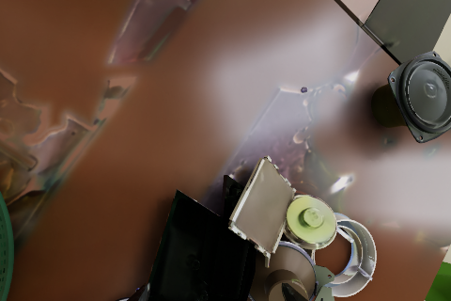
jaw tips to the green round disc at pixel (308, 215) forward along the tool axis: 6.3 cm
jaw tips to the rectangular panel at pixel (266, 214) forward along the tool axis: 5.7 cm
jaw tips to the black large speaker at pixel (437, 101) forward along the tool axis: 9.1 cm
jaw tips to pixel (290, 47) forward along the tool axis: 11.0 cm
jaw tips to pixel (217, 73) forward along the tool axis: 8.9 cm
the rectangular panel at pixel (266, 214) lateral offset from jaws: 4.8 cm to the right
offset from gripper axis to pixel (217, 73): 0.4 cm to the right and 15.7 cm up
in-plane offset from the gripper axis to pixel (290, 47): 8.5 cm to the right and 19.2 cm up
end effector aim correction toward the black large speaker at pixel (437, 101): 23.2 cm to the right and 13.0 cm up
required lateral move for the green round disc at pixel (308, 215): Right
